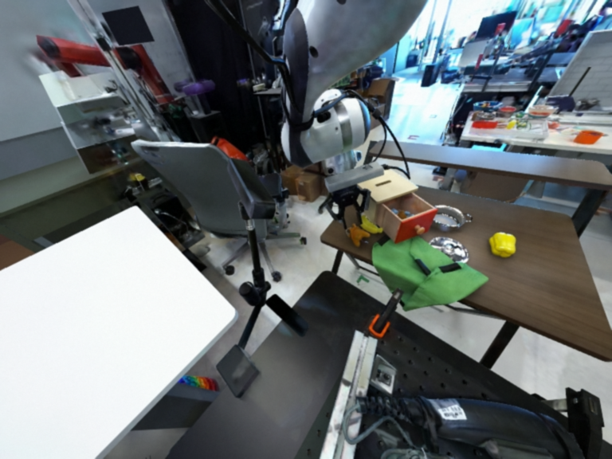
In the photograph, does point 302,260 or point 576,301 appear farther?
point 302,260

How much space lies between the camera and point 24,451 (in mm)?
317

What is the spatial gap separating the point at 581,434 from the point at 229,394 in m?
0.517

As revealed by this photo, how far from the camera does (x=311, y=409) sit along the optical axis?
314mm

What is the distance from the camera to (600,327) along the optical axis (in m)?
0.364

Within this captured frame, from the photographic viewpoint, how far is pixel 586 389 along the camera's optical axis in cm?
78.3

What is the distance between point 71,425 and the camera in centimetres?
33.5

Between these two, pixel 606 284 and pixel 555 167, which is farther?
pixel 606 284

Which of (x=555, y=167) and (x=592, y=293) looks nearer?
(x=592, y=293)

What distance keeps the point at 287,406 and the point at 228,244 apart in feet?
4.814

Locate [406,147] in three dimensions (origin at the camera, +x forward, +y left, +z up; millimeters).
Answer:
(742, -404, 331)

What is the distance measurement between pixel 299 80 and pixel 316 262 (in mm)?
1248

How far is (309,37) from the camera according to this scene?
0.182 metres

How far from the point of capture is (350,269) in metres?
1.313

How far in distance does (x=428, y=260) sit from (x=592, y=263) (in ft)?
5.267

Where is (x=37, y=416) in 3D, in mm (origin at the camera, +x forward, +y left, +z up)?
(349, 508, -353)

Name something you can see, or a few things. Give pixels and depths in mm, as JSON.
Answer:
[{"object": "silver pot lid", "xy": [453, 247], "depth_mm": 528}, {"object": "green cloth", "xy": [413, 256], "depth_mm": 513}, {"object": "yellow bell pepper", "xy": [504, 249], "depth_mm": 473}]

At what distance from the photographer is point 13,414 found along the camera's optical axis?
35.5cm
